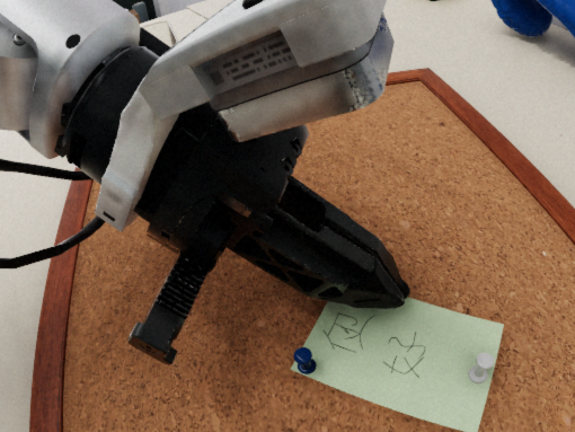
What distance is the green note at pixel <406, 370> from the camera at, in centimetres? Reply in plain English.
The range from the camera to the green note at pixel <406, 370> is 14.4cm.
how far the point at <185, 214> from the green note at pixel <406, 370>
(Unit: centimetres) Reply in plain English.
The Euclidean distance from the point at <185, 214> to the green note at pixel <406, 370> measures 10.1cm.
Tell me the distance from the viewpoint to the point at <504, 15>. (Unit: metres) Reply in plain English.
In camera coordinates, the point at <504, 15> has a depth of 0.389m.
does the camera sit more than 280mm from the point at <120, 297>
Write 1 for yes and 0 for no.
0
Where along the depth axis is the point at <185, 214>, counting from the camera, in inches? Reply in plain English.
The distance between the lens and the point at <185, 214> is 4.7in.
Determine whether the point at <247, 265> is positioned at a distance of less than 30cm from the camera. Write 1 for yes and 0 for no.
1
